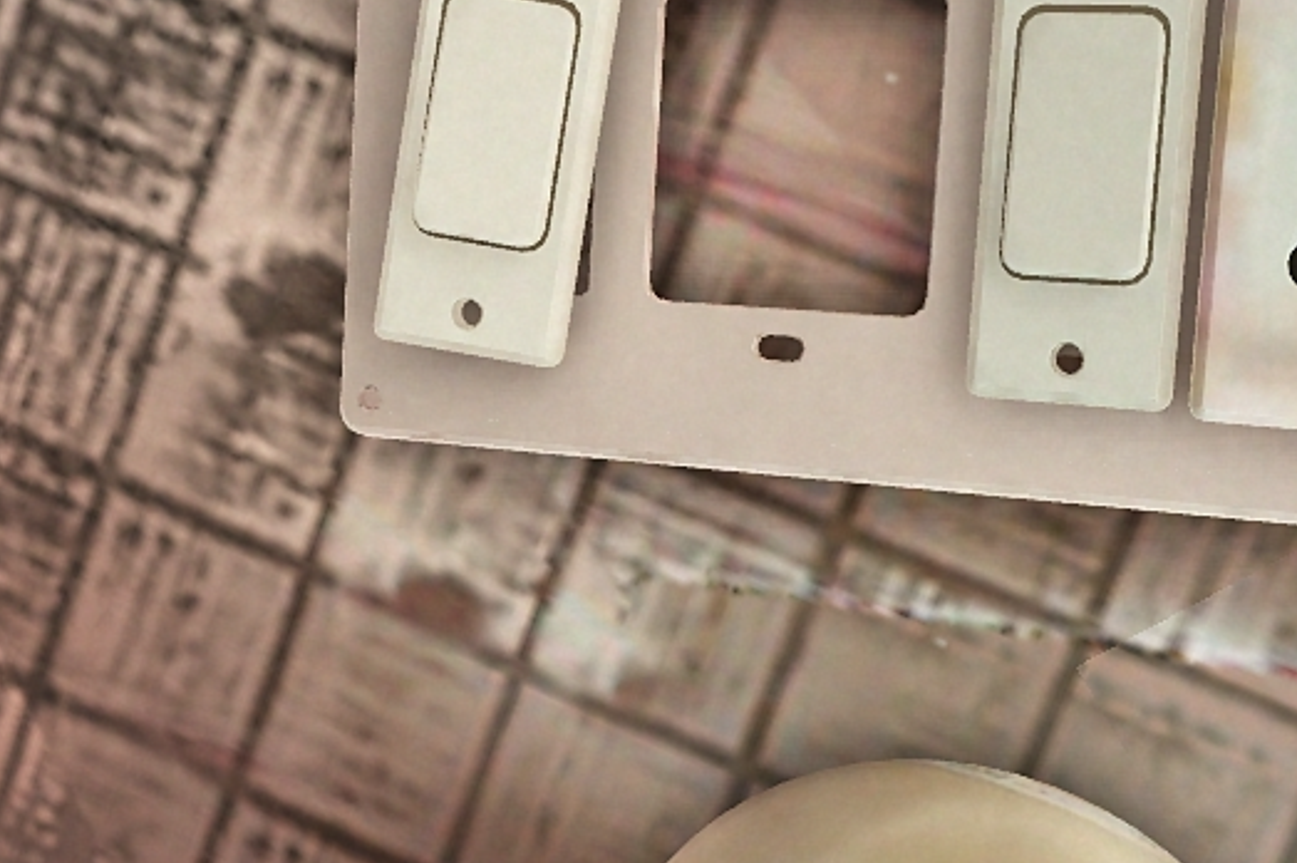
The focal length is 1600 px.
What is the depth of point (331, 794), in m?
0.223
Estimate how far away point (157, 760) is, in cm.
22.8
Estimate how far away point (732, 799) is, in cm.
21.1
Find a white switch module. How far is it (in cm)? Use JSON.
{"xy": [1092, 266], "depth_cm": 17.2}
